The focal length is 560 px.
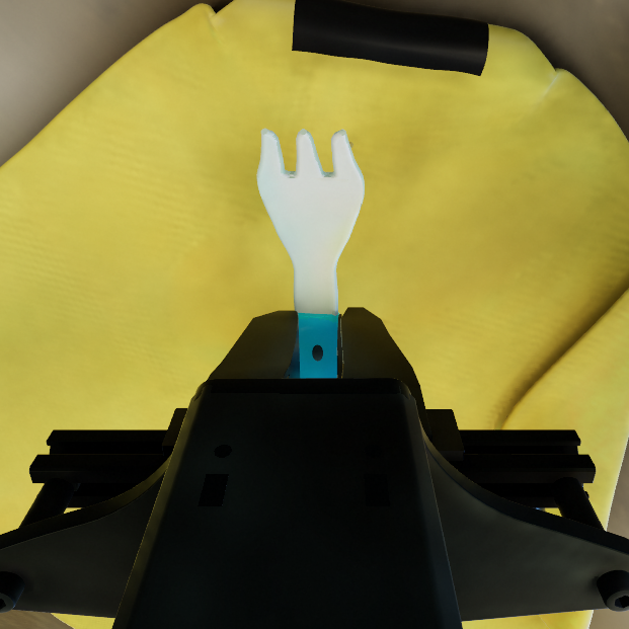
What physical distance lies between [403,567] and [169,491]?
24mm

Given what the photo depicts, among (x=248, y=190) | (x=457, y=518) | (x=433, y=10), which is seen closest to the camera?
(x=457, y=518)

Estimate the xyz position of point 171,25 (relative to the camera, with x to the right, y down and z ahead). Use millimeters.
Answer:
(-36, -73, 135)

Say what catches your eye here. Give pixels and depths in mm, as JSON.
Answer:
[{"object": "fork", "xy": [310, 199], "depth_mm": 120}]

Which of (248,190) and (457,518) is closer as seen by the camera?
(457,518)

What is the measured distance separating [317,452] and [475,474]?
49 millimetres

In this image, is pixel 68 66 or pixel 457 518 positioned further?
pixel 68 66

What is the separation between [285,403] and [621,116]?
0.14 m

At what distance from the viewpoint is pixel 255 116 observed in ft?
0.48

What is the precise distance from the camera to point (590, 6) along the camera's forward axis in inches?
5.28

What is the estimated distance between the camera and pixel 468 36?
12.6 cm

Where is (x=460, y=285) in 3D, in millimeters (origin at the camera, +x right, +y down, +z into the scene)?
(46, -10, 175)

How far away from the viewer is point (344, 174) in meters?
0.11

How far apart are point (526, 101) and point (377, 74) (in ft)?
0.13

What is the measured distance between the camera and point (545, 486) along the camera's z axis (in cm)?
10.5

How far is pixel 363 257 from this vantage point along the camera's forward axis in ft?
0.56

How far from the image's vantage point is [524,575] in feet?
0.28

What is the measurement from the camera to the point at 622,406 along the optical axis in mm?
191
